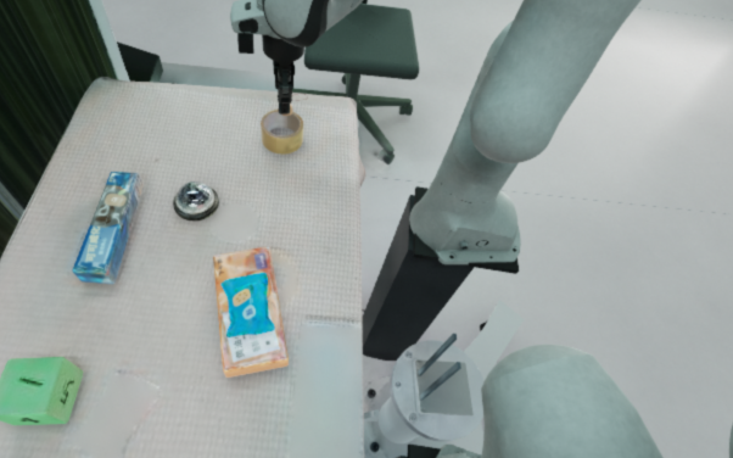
**Question:** Please report the distance between the lens and the blue cookie package at [99, 245]. Round it.
**Answer:** ~26 inches

**Question:** Could you estimate how far the blue wrapped snack packet at [242, 292] is from the camera? Round it.
**Answer:** ~26 inches

**Question:** Who's closer to the camera, the silver call bell at [196, 196] or the spot at pixel [514, 54]?
**Answer:** the spot at pixel [514, 54]

**Question:** depth from camera for the green number cube at [43, 390]
Round it.
**Answer:** ~20 inches

**Question:** what depth is the spot at pixel [335, 9] at
Round it.
**Answer:** ~23 inches

**Question:** The spot at pixel [485, 82] and the spot at pixel [574, 370]: which one is nearer to the camera?
**Answer:** the spot at pixel [574, 370]

